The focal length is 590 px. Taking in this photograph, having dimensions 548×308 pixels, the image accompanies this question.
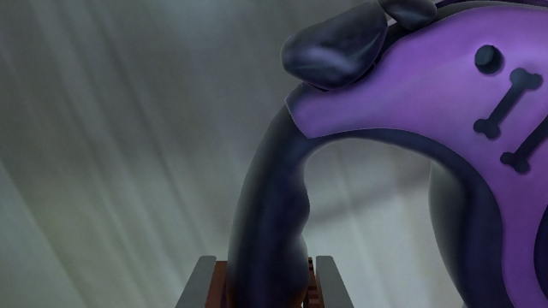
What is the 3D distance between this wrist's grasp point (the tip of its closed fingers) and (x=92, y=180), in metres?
0.11

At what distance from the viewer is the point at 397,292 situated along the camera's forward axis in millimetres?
250

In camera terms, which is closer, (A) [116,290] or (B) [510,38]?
(B) [510,38]

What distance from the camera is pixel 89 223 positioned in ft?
0.77

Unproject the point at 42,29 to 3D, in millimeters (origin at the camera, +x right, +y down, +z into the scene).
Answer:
(-79, -42, 200)

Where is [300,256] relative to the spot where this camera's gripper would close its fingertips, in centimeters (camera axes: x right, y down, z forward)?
(0.7, -1.1, -2.1)

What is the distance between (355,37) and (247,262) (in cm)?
4.8

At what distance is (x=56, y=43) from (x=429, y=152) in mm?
146

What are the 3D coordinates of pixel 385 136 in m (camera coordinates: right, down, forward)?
(0.019, -0.003, 0.103)

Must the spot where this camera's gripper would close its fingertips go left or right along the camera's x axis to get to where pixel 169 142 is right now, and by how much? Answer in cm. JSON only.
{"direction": "left", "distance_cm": 3.7}

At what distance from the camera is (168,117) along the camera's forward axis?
21.4 centimetres

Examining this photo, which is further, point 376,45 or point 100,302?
point 100,302

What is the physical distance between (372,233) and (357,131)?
0.14 metres

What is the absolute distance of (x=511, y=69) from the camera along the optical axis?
0.313ft

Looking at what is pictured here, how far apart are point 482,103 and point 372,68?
0.02 m

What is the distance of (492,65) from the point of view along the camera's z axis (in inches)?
3.86

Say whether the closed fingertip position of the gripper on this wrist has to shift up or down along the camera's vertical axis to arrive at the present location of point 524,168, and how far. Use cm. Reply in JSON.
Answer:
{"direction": "up", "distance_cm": 3.0}

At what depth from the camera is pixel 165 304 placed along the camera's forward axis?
0.25 m

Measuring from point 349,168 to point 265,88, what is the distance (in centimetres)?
4.5

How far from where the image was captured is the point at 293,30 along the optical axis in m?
0.20

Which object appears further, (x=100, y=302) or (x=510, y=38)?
(x=100, y=302)

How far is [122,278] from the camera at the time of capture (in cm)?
24.6

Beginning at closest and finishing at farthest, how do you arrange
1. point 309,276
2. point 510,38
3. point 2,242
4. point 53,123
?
point 510,38
point 309,276
point 53,123
point 2,242

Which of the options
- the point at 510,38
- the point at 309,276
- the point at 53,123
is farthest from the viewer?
the point at 53,123

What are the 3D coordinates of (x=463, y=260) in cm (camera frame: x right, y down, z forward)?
(3.7, 2.1, 11.4)

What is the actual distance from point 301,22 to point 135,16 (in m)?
0.06

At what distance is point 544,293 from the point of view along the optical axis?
0.11 metres
